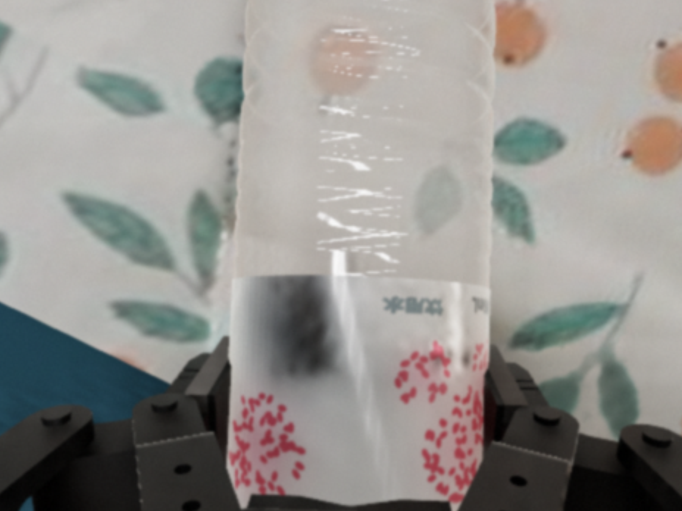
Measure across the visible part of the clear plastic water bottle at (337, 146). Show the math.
Actual span ~ 5.8 cm
Opposite edges: (239, 143), (492, 152)
Span in pixels = sqrt((492 - 239)**2 + (152 - 143)**2) = 253 px
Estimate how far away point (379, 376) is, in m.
0.115
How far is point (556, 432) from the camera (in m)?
0.107
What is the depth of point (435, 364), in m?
0.119
